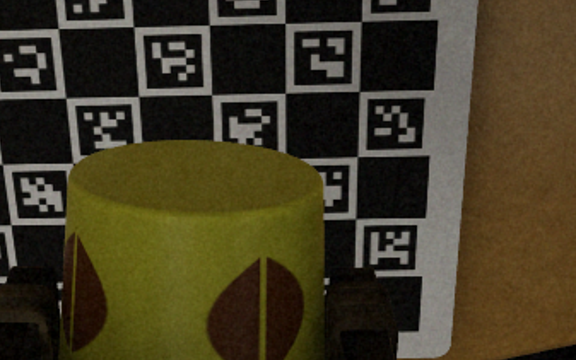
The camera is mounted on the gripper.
the yellow tub near (146, 343) camera depth: 15.1 cm
which nearer the surface at (236, 205) or the surface at (405, 338): The surface at (236, 205)
the surface at (260, 215) distance from lens: 14.9 cm
the surface at (390, 84) to the yellow tub near (146, 343) straight line: 17.8 cm
the surface at (255, 142) distance to camera: 32.3 cm
depth to the surface at (448, 311): 35.2 cm
the surface at (144, 81) depth estimate: 31.3 cm
